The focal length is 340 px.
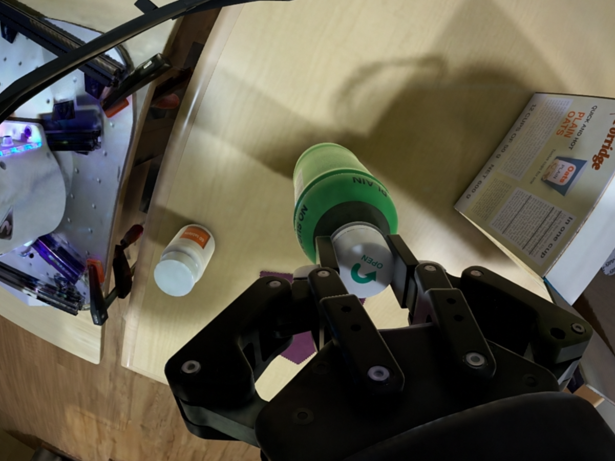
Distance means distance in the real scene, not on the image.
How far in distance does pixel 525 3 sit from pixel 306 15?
0.29 metres

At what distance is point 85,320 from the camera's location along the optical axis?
493mm

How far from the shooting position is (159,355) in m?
0.48

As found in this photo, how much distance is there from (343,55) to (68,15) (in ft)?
1.26

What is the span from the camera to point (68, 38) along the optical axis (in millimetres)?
308

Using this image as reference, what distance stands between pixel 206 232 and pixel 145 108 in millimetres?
184

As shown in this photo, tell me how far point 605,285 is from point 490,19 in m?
0.43

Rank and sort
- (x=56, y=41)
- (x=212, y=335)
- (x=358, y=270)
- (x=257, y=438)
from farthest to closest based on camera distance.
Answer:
(x=56, y=41), (x=358, y=270), (x=212, y=335), (x=257, y=438)

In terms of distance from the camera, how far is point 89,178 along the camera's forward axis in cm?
39.0

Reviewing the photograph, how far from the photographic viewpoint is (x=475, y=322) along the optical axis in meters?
0.09

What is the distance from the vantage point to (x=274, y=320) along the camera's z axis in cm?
11.8

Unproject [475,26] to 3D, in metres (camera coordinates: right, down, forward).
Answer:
(0.200, -0.245, 0.314)

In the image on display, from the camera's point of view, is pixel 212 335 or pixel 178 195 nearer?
pixel 212 335

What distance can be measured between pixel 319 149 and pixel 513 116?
10.63 inches

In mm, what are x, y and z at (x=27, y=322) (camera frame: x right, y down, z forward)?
(-570, 187, 497)

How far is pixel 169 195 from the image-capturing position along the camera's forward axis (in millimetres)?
381

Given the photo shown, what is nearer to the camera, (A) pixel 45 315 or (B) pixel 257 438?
(B) pixel 257 438

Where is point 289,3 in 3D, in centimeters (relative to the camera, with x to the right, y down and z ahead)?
(-2.0, -24.6, 30.5)

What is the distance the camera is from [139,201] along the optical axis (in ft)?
3.81

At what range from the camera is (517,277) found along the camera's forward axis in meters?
0.45

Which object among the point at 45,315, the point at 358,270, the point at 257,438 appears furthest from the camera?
the point at 45,315

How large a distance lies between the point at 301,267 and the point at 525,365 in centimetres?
9.5

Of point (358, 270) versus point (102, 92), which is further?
point (102, 92)
